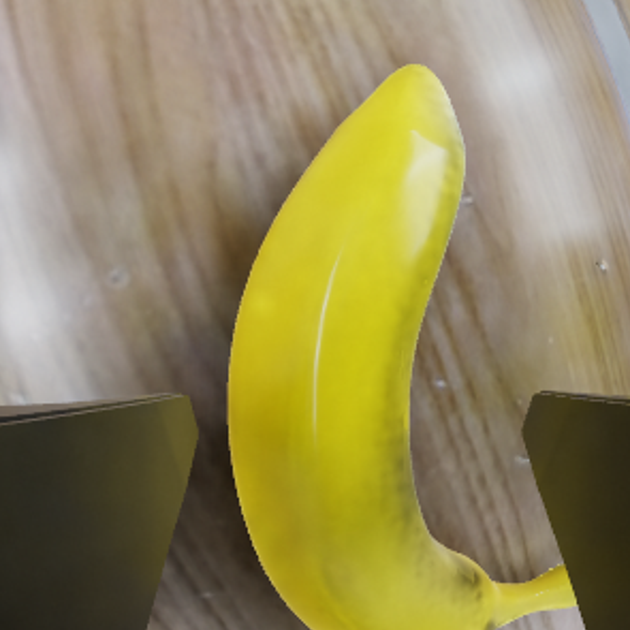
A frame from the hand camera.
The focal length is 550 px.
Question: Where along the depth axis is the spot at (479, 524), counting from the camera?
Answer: Estimated at 156 millimetres.

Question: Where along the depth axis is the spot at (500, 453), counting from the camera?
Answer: Estimated at 157 millimetres.

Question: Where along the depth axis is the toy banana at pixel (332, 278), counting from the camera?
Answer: Estimated at 102 millimetres.

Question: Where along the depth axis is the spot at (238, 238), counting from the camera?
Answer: Estimated at 131 millimetres.

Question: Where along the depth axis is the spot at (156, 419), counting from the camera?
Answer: Estimated at 82 millimetres.

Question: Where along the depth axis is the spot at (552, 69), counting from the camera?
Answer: Estimated at 159 millimetres.

